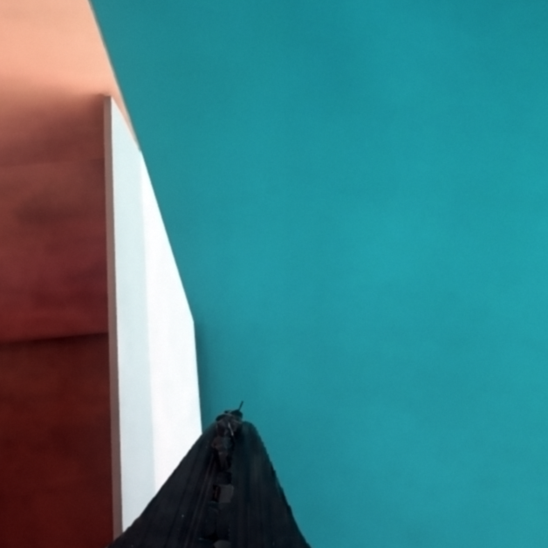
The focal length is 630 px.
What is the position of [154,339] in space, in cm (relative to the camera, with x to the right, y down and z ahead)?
(-3.5, 1.9, 18.2)

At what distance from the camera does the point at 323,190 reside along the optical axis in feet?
1.42

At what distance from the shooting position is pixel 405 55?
1.542 ft

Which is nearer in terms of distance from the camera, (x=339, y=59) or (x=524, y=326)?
(x=524, y=326)

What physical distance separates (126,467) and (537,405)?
0.34 m

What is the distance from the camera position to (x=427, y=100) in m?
0.46

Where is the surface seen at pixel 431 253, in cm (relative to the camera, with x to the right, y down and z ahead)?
(10.5, -1.4, 42.5)

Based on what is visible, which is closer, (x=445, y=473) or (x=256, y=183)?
(x=445, y=473)

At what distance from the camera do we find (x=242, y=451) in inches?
3.19

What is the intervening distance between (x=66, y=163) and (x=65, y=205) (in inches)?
1.18

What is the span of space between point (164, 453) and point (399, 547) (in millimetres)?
239

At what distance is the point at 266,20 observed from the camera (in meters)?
0.47

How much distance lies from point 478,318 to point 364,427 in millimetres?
104

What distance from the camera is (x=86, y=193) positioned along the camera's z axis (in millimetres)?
204

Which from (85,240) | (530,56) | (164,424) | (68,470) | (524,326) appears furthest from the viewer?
(530,56)

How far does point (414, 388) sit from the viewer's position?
0.40 m

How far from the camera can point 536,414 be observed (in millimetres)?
396

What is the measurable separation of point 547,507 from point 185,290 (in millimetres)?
257

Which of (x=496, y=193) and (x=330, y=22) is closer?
(x=496, y=193)

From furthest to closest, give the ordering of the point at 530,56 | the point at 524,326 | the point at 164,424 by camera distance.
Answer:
the point at 530,56, the point at 524,326, the point at 164,424

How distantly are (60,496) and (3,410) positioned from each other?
63mm

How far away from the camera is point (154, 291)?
0.631 feet

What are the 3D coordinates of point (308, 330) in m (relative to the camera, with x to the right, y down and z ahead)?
(0.022, 0.036, 0.405)
